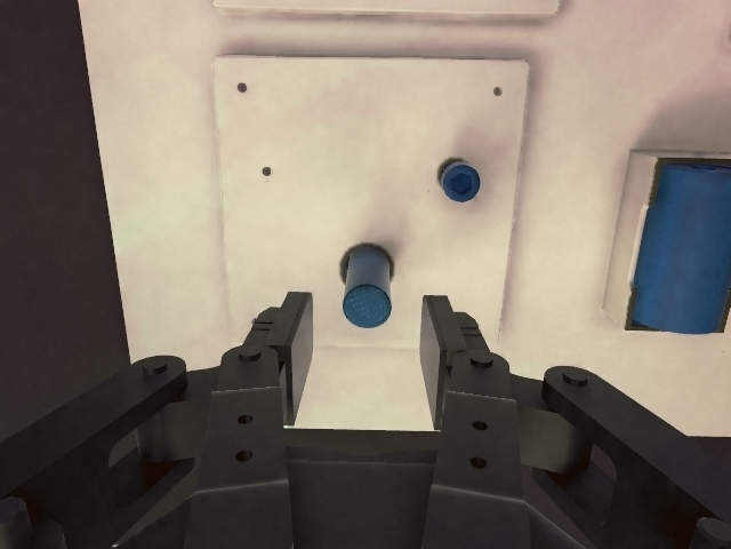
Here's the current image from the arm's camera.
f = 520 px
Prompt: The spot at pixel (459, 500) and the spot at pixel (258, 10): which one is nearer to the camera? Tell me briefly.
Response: The spot at pixel (459, 500) is closest.

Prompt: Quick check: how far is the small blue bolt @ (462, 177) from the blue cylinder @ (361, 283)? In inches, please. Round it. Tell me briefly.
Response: That's roughly 2 in.

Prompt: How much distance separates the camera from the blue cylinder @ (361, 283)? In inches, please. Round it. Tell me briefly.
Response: About 7 in from the camera.

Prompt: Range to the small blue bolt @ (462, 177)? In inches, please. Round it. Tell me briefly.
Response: It's 7 in away.

